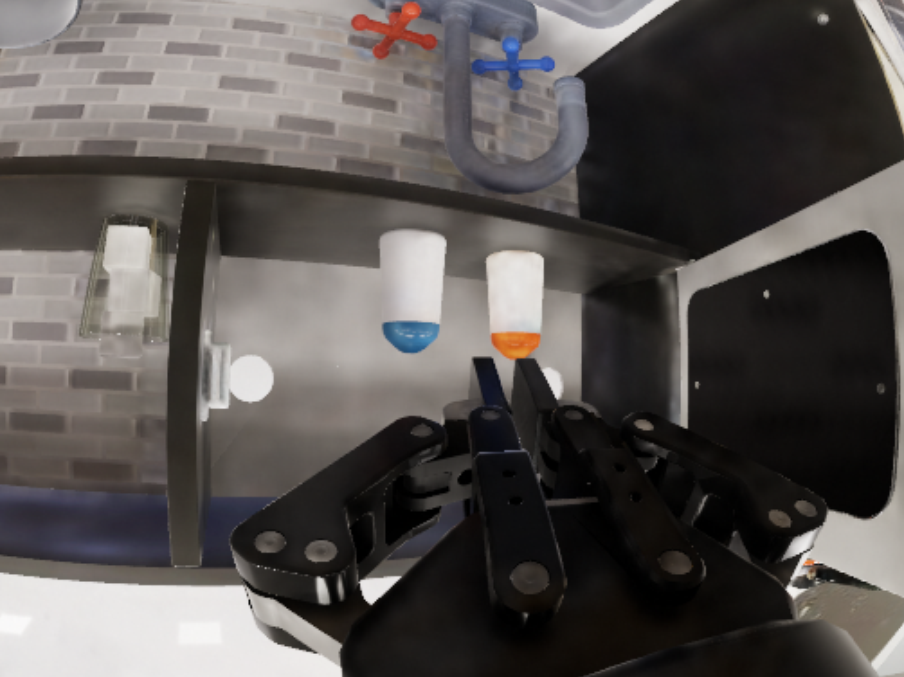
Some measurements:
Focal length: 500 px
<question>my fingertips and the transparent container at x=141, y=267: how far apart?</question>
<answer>167 millimetres</answer>
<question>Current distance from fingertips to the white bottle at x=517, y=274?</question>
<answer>118 millimetres</answer>
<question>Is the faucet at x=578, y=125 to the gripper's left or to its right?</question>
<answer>right</answer>
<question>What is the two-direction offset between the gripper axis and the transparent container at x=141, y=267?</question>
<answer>left 154 millimetres, up 33 millimetres</answer>
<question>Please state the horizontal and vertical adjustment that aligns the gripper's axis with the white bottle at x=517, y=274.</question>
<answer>right 30 millimetres, up 11 millimetres</answer>
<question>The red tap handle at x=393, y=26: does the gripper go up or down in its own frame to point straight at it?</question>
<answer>up</answer>
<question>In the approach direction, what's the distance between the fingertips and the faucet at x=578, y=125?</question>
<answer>138 millimetres</answer>
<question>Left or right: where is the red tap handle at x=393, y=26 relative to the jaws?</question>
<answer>left</answer>
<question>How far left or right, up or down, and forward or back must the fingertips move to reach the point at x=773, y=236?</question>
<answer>right 139 millimetres, up 54 millimetres, forward 39 millimetres</answer>
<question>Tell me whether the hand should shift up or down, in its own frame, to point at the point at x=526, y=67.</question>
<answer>up</answer>
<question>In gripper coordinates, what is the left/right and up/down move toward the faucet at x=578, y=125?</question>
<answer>right 69 millimetres, up 97 millimetres</answer>
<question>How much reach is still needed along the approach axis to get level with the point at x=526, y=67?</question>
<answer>210 millimetres</answer>
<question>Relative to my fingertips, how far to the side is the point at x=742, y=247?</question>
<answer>right 139 millimetres</answer>
